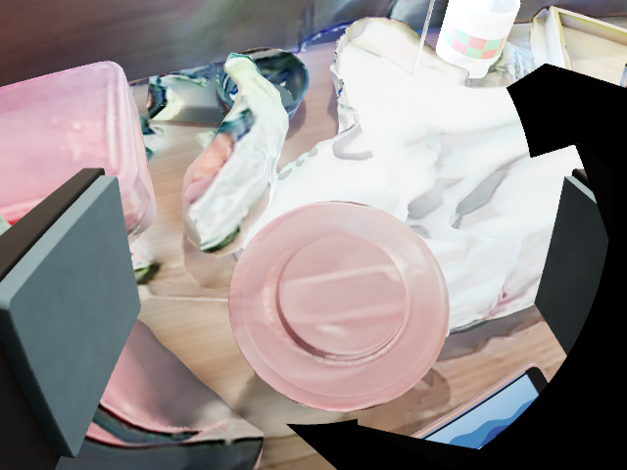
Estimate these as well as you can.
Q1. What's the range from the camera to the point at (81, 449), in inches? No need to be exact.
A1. Somewhere near 12 in.

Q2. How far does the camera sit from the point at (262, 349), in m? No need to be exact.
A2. 0.24 m, roughly.

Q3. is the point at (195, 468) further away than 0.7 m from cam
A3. no

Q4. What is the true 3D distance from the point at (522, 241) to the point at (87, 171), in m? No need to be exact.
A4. Around 0.39 m.

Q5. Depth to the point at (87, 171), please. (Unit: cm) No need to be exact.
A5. 8 cm from the camera.

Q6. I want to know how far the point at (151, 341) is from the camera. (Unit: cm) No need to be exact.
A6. The camera is 37 cm from the point at (151, 341).

